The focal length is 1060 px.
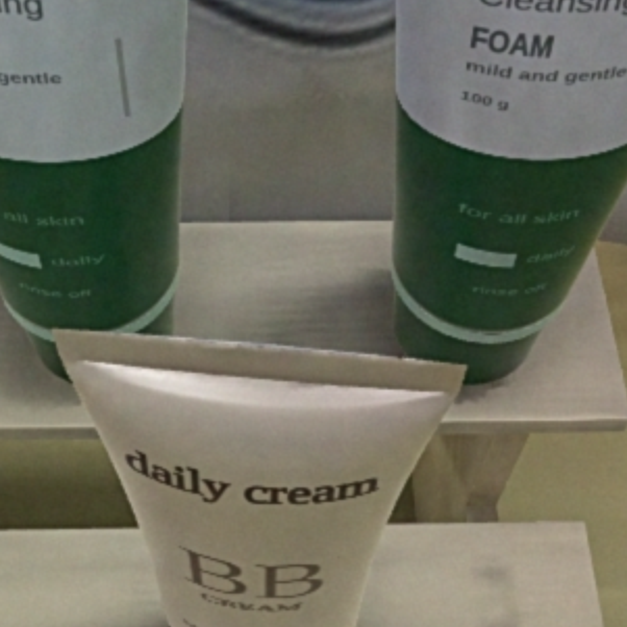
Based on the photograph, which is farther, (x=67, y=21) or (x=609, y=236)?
(x=609, y=236)

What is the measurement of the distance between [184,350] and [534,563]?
0.452 ft

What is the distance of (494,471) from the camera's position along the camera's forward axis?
0.742 feet

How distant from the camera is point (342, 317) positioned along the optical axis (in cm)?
21.5

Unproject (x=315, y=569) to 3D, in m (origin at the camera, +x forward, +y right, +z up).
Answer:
(0.143, 0.000, -0.035)

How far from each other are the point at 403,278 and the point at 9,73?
7.9 cm

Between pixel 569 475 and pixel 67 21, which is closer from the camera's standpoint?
pixel 67 21

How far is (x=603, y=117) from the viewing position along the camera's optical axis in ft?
0.483

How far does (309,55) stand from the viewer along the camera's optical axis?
276 mm

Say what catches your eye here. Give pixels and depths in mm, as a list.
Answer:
- beige cream tube (255, 555): 138 mm

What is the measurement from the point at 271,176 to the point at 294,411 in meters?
0.232

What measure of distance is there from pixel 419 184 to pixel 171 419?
0.208ft

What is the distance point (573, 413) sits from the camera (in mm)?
205

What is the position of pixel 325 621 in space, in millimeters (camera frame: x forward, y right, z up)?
(165, 2, -49)

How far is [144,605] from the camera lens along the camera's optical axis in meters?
0.220

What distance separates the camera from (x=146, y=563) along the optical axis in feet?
0.738

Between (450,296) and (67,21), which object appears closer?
(67,21)

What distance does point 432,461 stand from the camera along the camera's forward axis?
287 millimetres
